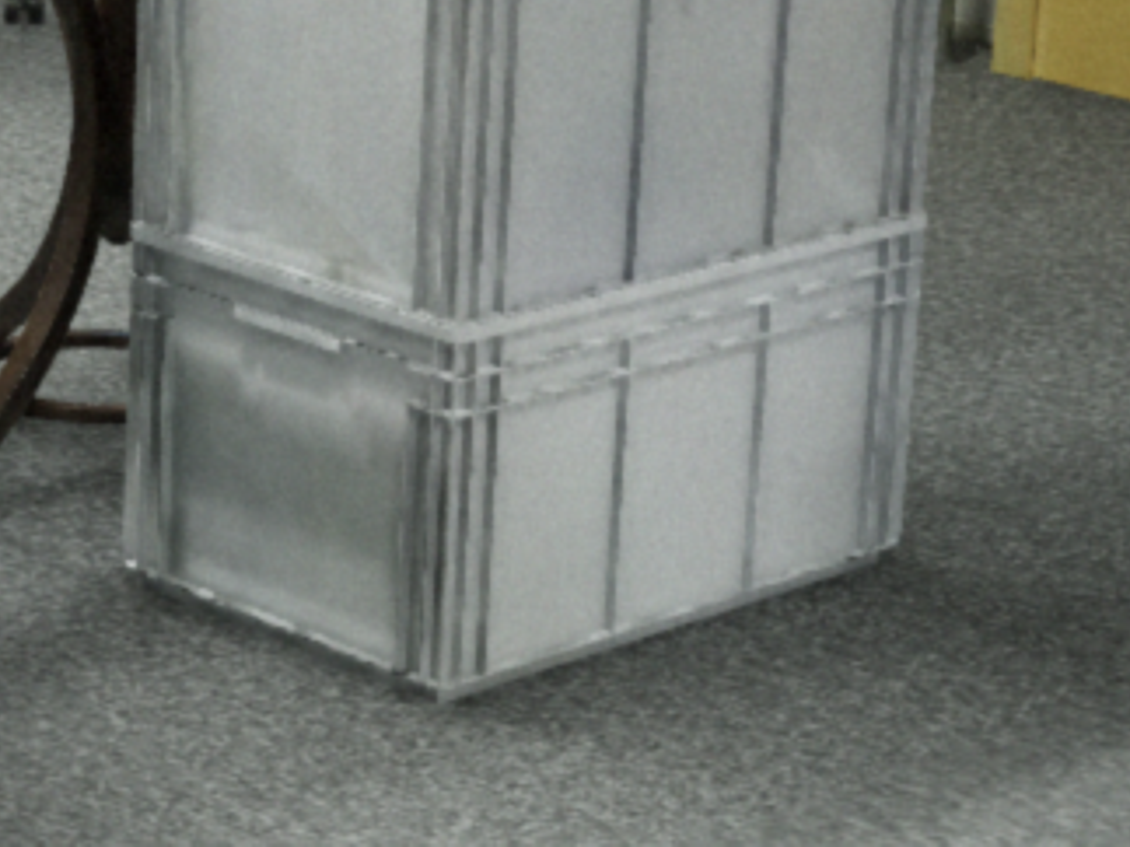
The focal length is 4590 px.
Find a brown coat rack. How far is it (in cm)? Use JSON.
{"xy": [40, 295], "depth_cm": 420.2}
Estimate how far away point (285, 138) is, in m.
3.747
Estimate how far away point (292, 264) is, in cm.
376.6
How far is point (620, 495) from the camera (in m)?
3.818
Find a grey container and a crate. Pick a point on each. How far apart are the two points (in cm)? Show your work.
Grey container: pixel (306, 110), depth ≈ 372.4 cm
Crate: pixel (484, 498), depth ≈ 371.2 cm
Offset across the image ≈ 34.6 cm
Depth offset = 372.4 - 371.2 = 1.2 cm
Straight-line distance = √(offset across the image² + depth offset²) = √(34.6² + 1.2²) = 34.6 cm
